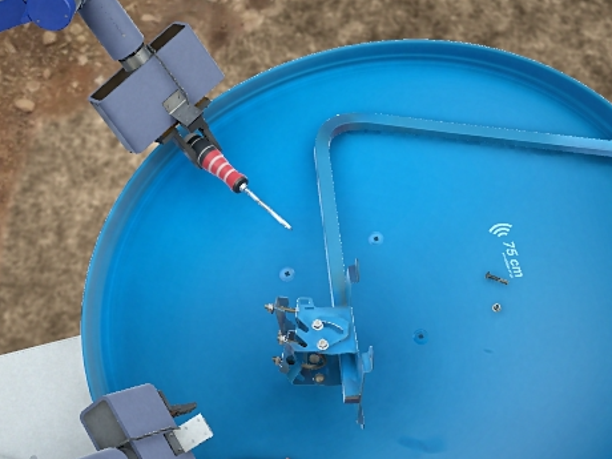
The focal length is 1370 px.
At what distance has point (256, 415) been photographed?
5.377ft

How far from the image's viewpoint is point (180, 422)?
1.646 metres

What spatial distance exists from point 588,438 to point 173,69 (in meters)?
0.664

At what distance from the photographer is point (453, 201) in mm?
1731

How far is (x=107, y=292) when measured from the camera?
1.712 metres

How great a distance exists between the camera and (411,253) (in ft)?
5.595

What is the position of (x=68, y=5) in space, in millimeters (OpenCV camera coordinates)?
(-264, -249, 1510)

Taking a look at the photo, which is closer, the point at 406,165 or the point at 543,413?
the point at 543,413

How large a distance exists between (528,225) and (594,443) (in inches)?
10.99

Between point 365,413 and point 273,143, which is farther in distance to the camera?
point 273,143

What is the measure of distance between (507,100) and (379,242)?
0.268 metres

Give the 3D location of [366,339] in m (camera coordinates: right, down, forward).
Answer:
(0.073, 0.134, 1.666)

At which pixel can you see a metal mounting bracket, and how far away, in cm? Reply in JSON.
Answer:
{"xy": [346, 367], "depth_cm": 153.7}

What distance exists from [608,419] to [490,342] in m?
0.166

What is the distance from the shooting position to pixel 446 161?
69.05 inches

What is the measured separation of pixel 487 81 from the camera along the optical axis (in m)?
1.817

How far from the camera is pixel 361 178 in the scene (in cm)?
174.5
